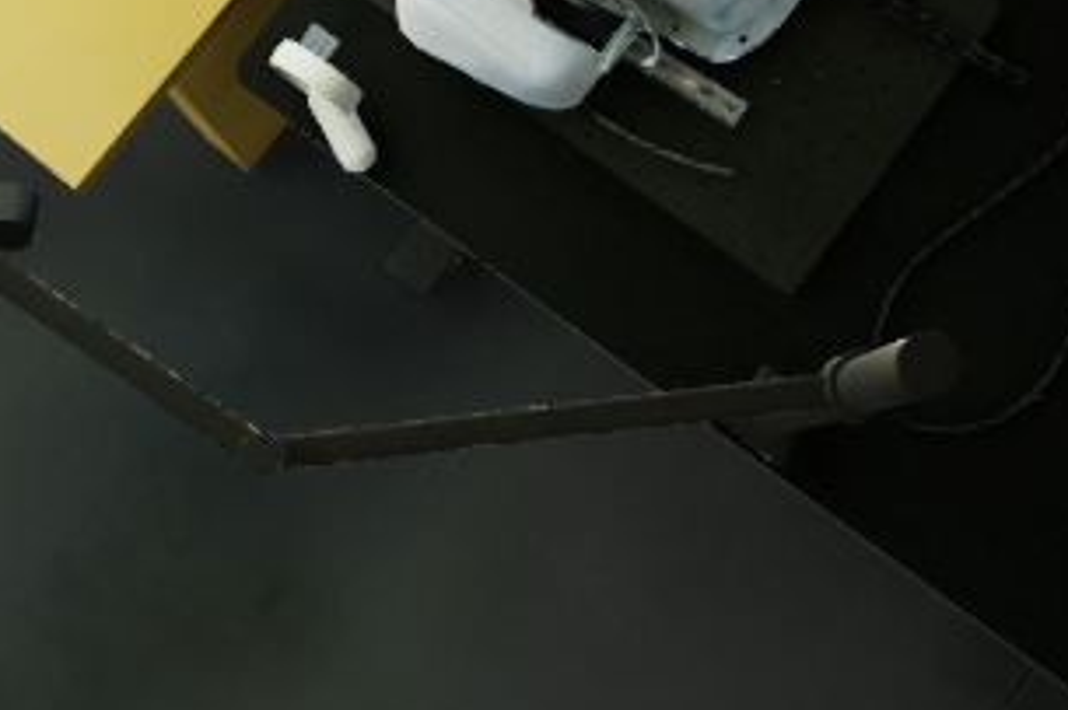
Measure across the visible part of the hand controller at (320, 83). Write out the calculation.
Physical size ~ 12.6 cm
Opposite edges: (290, 42), (374, 159)
Size in the image = sqrt((374 - 290)**2 + (159 - 42)**2) = 144 px
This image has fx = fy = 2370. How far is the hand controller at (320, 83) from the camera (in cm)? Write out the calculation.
Distance from the camera = focal length * physical size / size in the image = 2370 * 12.6 / 144 = 207.4 cm
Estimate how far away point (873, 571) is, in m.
2.909
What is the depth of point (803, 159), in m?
1.996
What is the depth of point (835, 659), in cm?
290.4
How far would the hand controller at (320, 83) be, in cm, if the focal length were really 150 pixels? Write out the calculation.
Distance from the camera = focal length * physical size / size in the image = 150 * 12.6 / 144 = 13.1 cm
